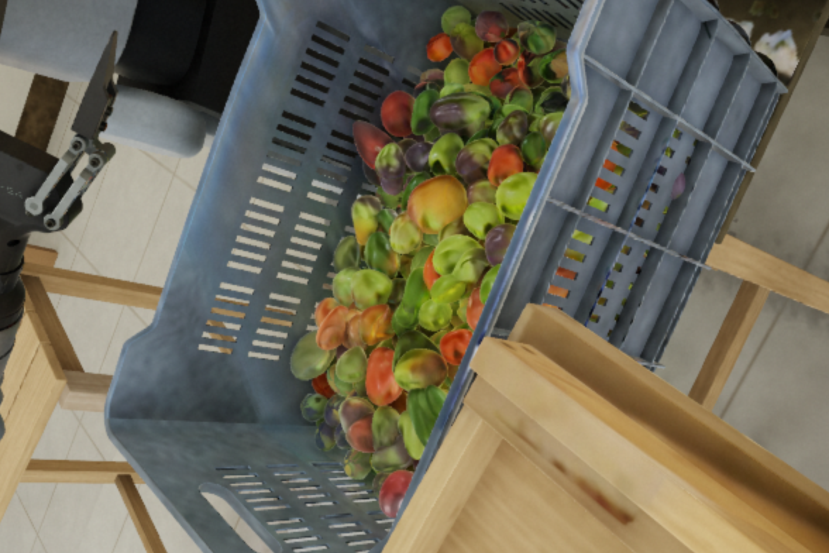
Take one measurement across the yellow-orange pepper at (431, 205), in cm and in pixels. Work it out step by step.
Real size ~ 6.0 cm
Endpoints: (413, 220), (460, 184)
Size in the image = sqrt((460 - 413)**2 + (220 - 184)**2) = 59 px
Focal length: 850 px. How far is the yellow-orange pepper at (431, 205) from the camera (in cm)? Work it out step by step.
Depth = focal length * real size / size in the image = 850 * 6.0 / 59 = 86.4 cm
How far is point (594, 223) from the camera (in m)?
0.639
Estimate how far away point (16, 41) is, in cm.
80.3
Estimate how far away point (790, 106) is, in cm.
127.5
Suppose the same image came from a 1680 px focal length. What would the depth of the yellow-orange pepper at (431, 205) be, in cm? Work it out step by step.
Depth = focal length * real size / size in the image = 1680 * 6.0 / 59 = 170.8 cm
